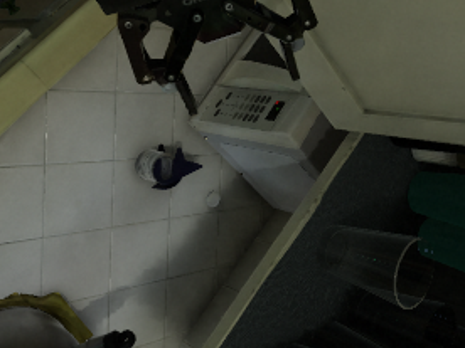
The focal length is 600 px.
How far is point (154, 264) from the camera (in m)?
1.031
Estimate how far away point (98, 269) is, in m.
0.953
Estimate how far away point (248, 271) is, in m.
1.149
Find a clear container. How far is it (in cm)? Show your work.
Position in the image: (381, 261)
Edge pixels: (324, 230), (431, 282)
Apparent size = √((431 - 324)² + (282 - 230)²) = 119 px
Physical size ≈ 15.0 cm
Depth = focal length × physical size / apparent size = 600 × 15.0 / 119 = 75.6 cm
